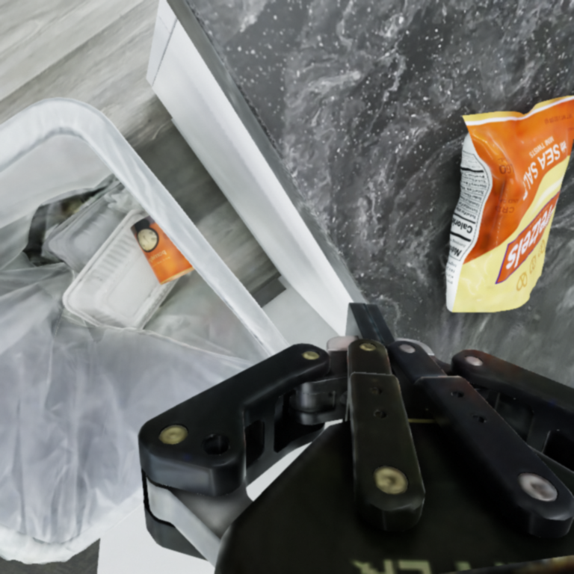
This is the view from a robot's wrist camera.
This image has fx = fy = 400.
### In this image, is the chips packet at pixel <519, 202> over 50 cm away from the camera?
No

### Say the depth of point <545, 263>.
32.2 cm

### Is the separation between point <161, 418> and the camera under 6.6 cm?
No

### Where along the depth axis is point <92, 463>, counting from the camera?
48.5 cm

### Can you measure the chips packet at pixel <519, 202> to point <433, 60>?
9.6 cm

